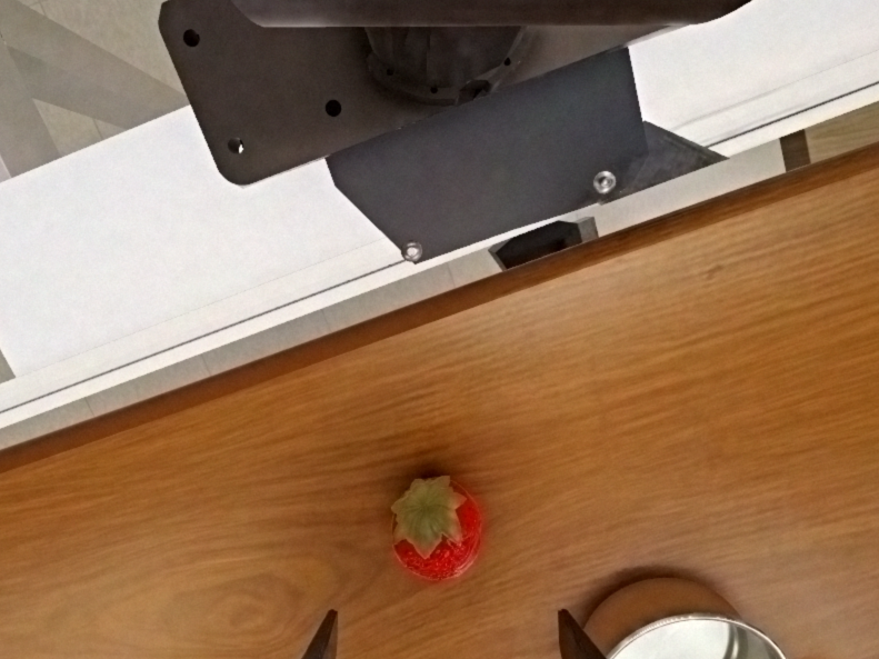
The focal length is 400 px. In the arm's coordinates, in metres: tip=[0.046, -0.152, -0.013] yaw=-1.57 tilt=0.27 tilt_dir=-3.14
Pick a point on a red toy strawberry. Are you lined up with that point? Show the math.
Red toy strawberry: pixel (429, 505)
Spot straight below the gripper: (441, 542)
Gap right in the image ~ -0.005 m
Gap up in the image ~ 0.008 m
Image right, in the arm's axes = (cos(yaw), sin(yaw)) = (cos(-1.57), sin(-1.57)) = (0.001, -1.000)
Image up, in the arm's axes = (-sin(yaw), cos(yaw)) = (1.000, 0.001)
Move = gap right * image right + gap up * image up = -0.005 * (0.001, -1.000) + 0.008 * (1.000, 0.001) = (0.008, 0.005) m
Target = tip + move = (0.046, -0.152) + (0.008, 0.005) = (0.054, -0.147) m
Length of the move = sqrt(0.008**2 + 0.005**2) = 0.009 m
Lined up (within 0.02 m)? 0.009 < 0.02, so yes
